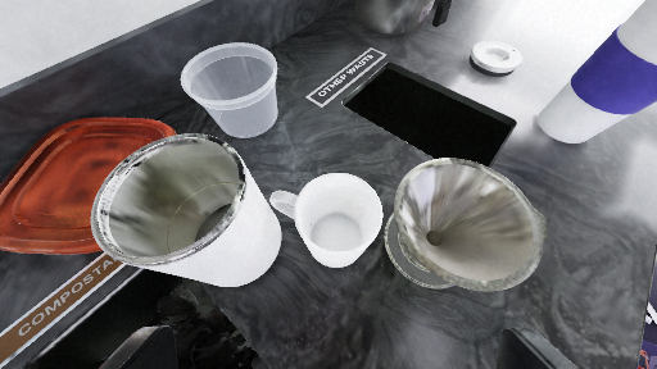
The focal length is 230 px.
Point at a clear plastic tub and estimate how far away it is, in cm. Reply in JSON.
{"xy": [240, 80], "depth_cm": 34.9}
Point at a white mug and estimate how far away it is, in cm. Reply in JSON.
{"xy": [344, 218], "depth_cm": 26.5}
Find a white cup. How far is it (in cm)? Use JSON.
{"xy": [155, 208], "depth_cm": 18.8}
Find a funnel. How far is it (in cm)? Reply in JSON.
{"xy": [502, 249], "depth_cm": 18.6}
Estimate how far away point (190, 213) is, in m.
0.23
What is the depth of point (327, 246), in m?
0.25
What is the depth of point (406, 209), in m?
0.20
